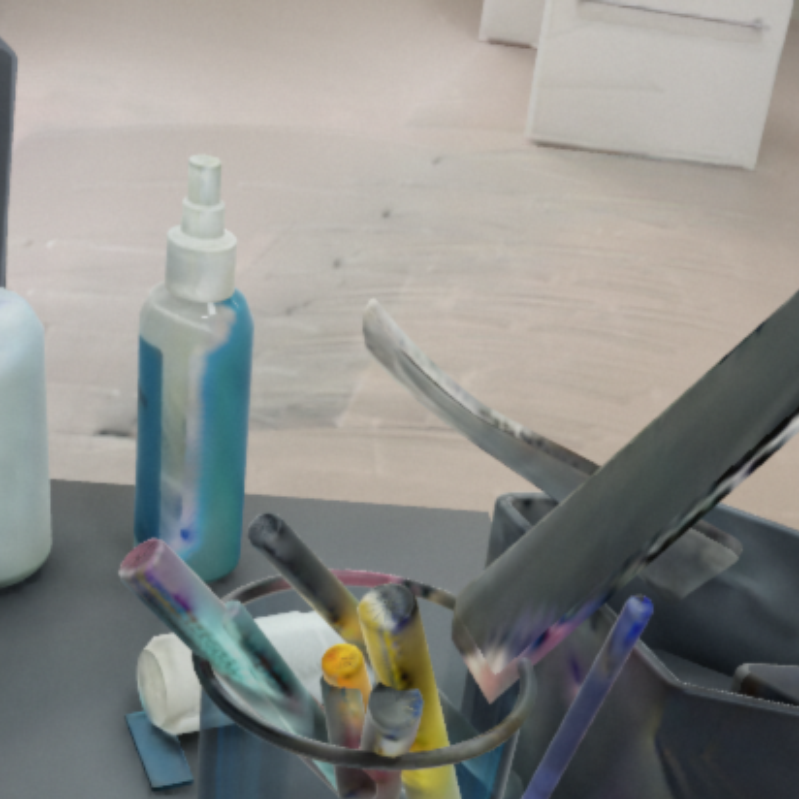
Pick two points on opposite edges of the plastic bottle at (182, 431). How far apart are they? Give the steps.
Actual size ≈ 3.9 cm
Edge pixels: (137, 429), (248, 436)
Size in pixels = √((248 − 137)² + (436 − 429)²) = 111 px
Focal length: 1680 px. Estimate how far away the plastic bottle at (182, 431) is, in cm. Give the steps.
Depth = focal length × actual size ÷ size in pixels = 1680 × 3.9 ÷ 111 = 59.0 cm
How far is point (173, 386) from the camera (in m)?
0.59
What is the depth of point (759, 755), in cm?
45.0
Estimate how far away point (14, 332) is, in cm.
56.5
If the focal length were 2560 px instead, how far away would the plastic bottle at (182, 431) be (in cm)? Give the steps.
Depth = focal length × actual size ÷ size in pixels = 2560 × 3.9 ÷ 111 = 89.9 cm
